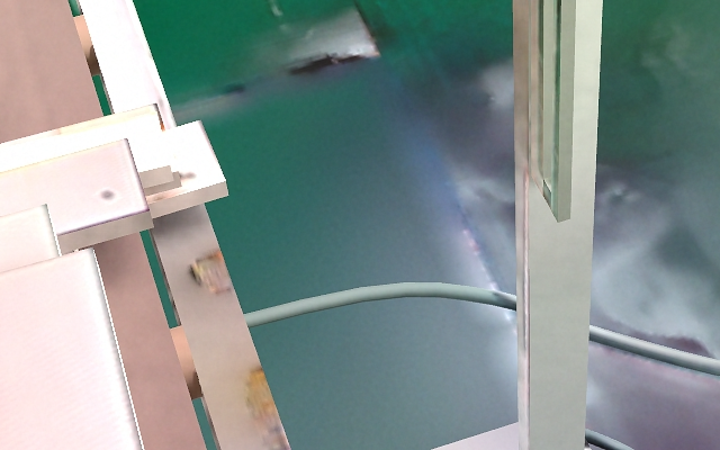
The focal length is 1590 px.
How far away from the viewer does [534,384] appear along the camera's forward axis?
1.364 metres

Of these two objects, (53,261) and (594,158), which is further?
(594,158)

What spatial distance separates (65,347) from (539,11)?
394mm

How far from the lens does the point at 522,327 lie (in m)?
1.328

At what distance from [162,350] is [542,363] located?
0.331 meters

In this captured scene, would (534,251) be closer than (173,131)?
Yes

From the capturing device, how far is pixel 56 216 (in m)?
1.127

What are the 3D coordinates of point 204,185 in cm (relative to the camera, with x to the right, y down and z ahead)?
(-12.9, -3.3, 131.3)

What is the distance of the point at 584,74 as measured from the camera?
111.4 centimetres

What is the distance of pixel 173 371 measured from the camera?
1.207 meters

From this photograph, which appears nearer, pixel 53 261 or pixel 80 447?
pixel 80 447

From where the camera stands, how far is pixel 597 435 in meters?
1.814

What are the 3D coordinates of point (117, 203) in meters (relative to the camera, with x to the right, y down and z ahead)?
(-0.172, -0.016, 1.131)

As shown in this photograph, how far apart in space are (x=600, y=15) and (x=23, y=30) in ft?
2.081

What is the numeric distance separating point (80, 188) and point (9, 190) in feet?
0.171

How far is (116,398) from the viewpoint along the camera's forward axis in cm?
81.2

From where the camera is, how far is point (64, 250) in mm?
1125
